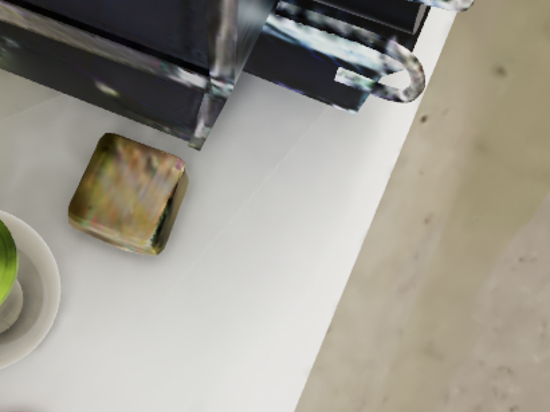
**how far away is pixel (69, 105) from the camera in this shot
In cm, please.**
The depth is 81.6 cm.

**please estimate depth for pixel (216, 185)
In cm, please.**
The depth is 80.1 cm.

**Pixel (417, 128) and pixel (387, 8): which is further from the camera?**
Pixel (417, 128) is deeper.

**Does the camera see pixel (405, 247) from a shorter distance than pixel (81, 346)?**
No

**i need the depth for pixel (264, 69)
In cm, please.**
75.8 cm.

**What's the distance between pixel (69, 105) and pixel (216, 185) in cm?**
About 13.9 cm.

**Any idea how far pixel (387, 8) is from pixel (417, 128) in cm?**
My estimate is 117.6 cm.

**Measure the straight-line distance from pixel (81, 346) to pixel (264, 69). In cm, please.**
I get 25.2 cm.

